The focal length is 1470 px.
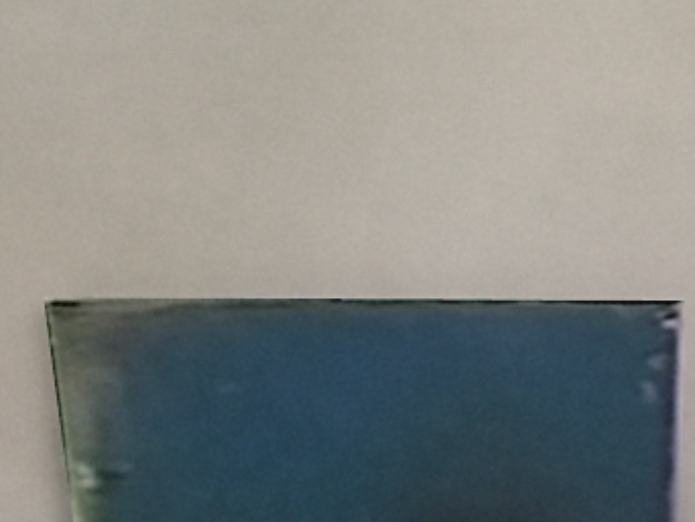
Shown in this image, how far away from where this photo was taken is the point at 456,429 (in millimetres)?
124

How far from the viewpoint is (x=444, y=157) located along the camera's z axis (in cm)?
14.2

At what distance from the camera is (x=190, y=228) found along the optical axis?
0.449ft

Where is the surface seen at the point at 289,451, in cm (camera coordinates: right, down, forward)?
(-0.5, 1.6, 12.3)

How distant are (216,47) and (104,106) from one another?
1.3cm

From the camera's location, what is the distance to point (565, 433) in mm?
125

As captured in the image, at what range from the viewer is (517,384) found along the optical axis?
0.417 feet

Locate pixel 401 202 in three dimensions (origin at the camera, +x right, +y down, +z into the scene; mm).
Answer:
(5, -6, 139)

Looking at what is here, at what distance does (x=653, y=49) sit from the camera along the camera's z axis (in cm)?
15.1

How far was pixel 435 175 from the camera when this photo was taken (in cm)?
14.1

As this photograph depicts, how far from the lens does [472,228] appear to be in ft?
0.452

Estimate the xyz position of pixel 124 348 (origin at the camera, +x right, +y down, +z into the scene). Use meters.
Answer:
(-0.020, 0.008, 0.128)

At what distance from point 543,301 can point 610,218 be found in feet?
0.041

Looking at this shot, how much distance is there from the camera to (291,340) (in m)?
0.129
